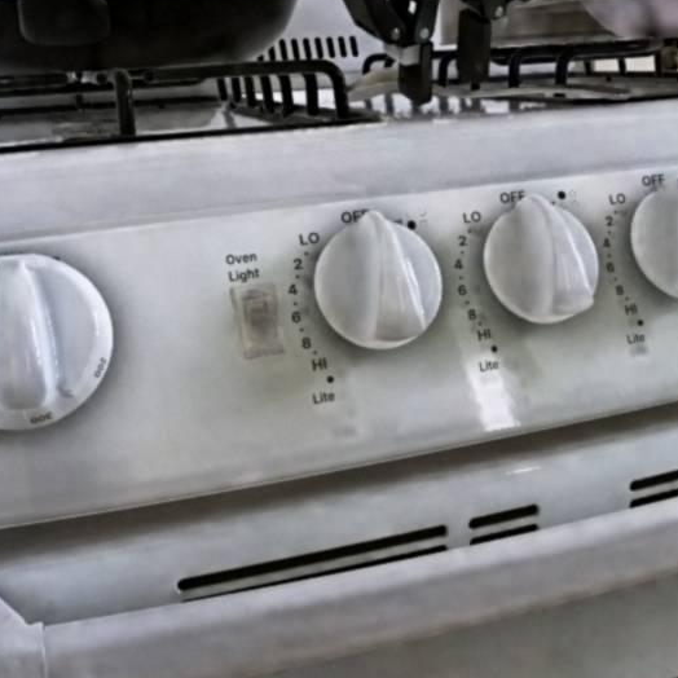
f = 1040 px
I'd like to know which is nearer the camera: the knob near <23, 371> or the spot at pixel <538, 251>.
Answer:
knob near <23, 371>
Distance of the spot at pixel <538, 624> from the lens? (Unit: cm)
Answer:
46.0
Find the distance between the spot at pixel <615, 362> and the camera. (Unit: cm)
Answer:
44.5
